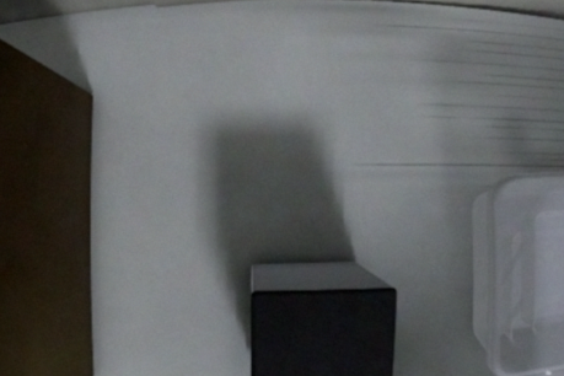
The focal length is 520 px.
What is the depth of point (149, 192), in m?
0.42
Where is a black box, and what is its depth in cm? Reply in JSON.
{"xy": [348, 331], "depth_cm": 29.1}
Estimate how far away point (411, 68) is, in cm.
39.9
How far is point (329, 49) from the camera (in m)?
0.41
